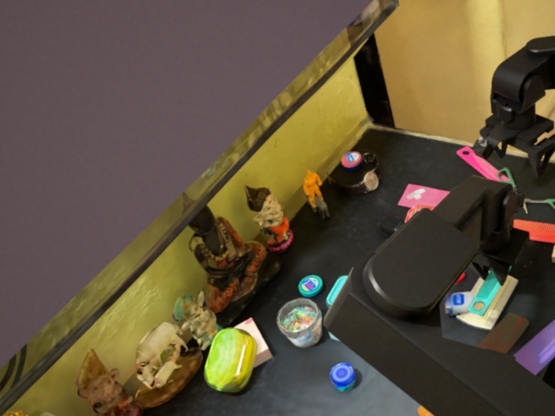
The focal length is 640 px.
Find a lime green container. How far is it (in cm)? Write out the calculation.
Location: (225, 345)
Edge pixels: (220, 390), (237, 328)
Size in the image = sqrt((237 - 220)^2 + (390 - 328)^2) = 64 px
Actual size: about 10.4 cm
Depth = focal length * actual size / size in the image = 640 * 10.4 / 64 = 104.0 cm
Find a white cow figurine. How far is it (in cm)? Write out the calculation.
Location: (158, 387)
Edge pixels: (137, 344), (182, 389)
Size in the image = sqrt((182 - 137)^2 + (389 - 344)^2) = 64 px
Actual size: about 10.7 cm
Depth = focal length * actual size / size in the image = 640 * 10.7 / 64 = 107.0 cm
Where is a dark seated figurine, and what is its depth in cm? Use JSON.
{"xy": [236, 275], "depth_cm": 115.5}
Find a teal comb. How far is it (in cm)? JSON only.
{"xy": [493, 285], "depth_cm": 103.1}
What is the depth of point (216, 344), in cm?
106.1
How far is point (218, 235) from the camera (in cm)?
111.6
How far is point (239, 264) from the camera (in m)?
1.140
